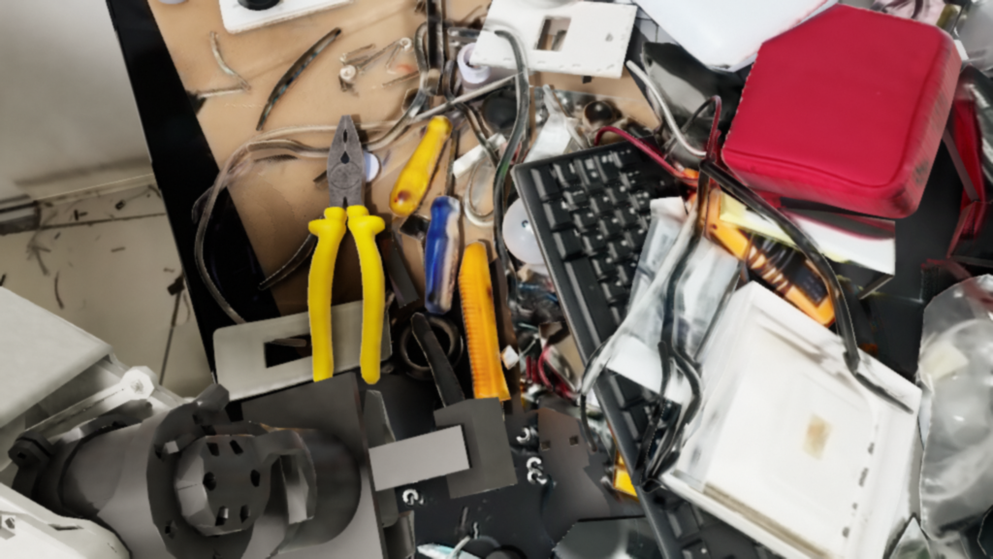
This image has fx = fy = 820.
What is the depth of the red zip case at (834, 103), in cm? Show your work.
Real size ≈ 14.3 cm
Endpoints: (745, 81), (943, 130)
Apparent size = sqrt((943 - 745)^2 + (130 - 81)^2) = 204 px
Depth = focal length * real size / apparent size = 820 * 14.3 / 204 = 57.5 cm
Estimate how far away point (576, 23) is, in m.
0.67
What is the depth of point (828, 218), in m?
0.58
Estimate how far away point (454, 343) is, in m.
0.61
